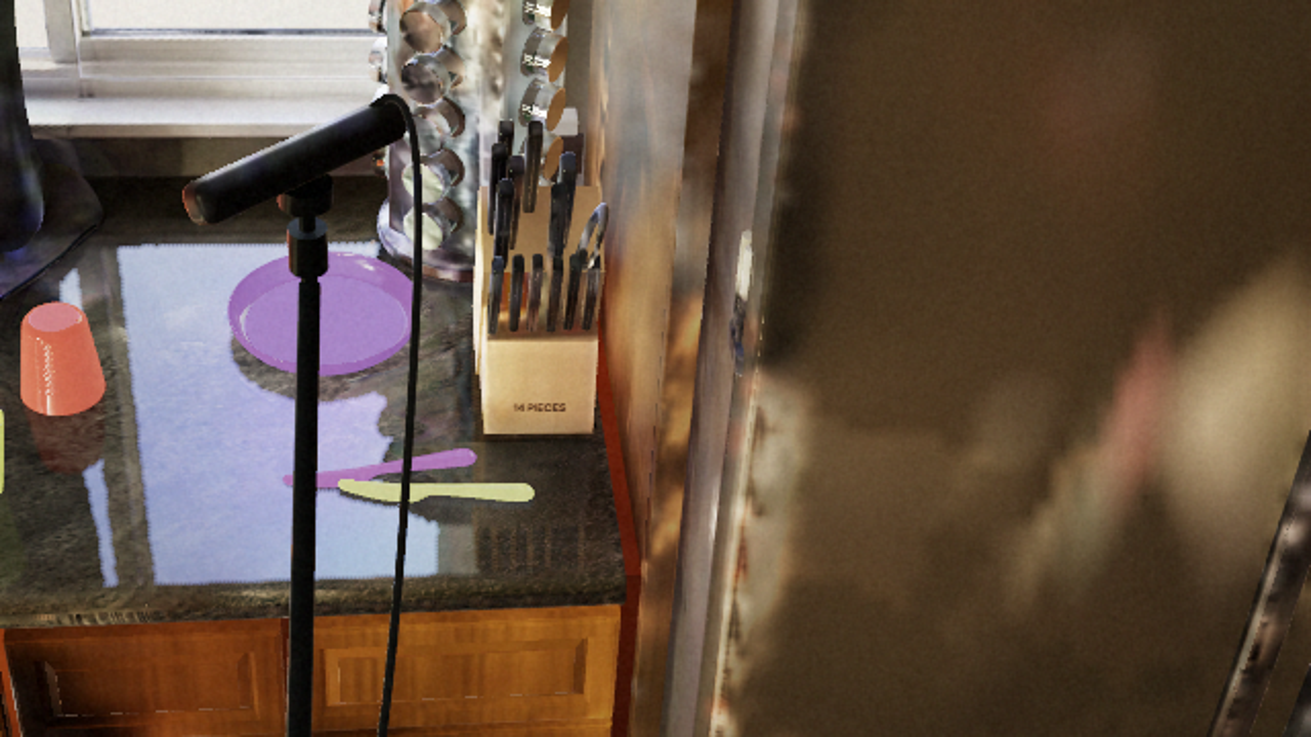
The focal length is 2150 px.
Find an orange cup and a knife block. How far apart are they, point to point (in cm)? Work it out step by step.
Orange cup: pixel (54, 347), depth ≈ 193.7 cm
Knife block: pixel (537, 316), depth ≈ 190.8 cm
Gap across the image ≈ 43.7 cm
Depth gap = 193.7 - 190.8 = 2.9 cm
Total distance = √(gap across the image² + depth gap²) = √(43.7² + 2.9²) = 43.8 cm
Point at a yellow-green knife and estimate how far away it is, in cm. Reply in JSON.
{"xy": [525, 494], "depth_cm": 192.5}
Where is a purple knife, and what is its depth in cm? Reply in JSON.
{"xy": [332, 482], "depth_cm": 192.6}
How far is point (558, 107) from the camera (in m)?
2.107
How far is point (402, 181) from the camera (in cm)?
215.1
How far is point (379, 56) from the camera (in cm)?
213.3
